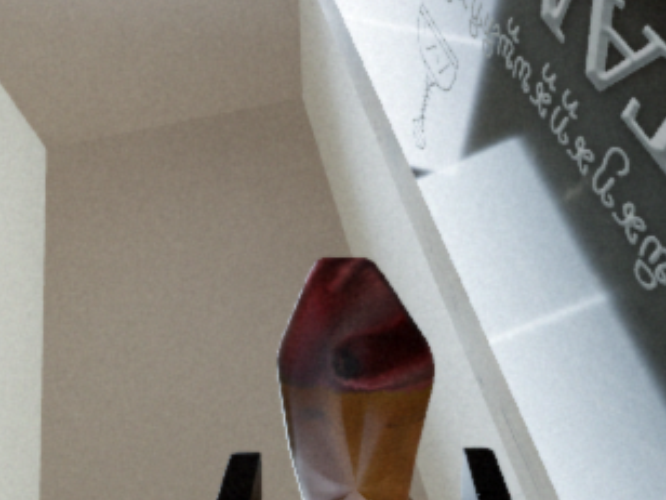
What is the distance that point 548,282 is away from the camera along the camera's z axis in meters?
0.253

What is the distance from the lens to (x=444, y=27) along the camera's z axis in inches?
10.82

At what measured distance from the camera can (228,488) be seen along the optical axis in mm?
163

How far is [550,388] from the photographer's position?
0.284 meters

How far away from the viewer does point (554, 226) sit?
231 mm

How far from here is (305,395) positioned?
0.147 m

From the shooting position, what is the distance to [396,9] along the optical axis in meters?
0.337

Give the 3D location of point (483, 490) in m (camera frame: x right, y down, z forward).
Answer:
(0.039, 0.057, 0.158)

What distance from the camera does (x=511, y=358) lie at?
0.321 m

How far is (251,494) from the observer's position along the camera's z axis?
16.3 centimetres
